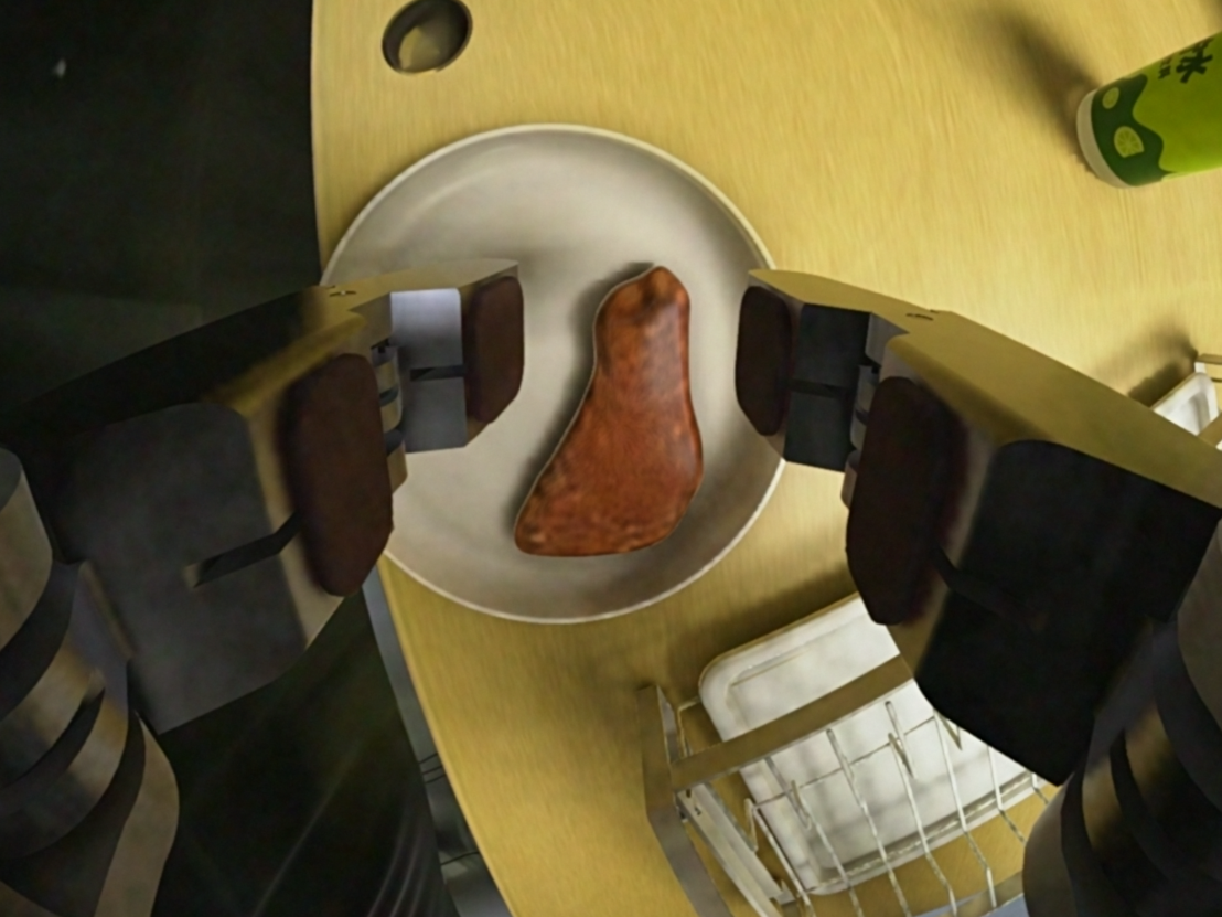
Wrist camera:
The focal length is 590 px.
[request] Is the brown meat slice more than 100 millimeters wide, edge to edge? Format: JSON
[reply] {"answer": false}
[request] What length does the brown meat slice have (mm)? Format: JSON
[reply] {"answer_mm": 124}
[request] Estimate the distance between the camera and the brown meat slice. Use mm. Format: JSON
[reply] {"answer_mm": 250}
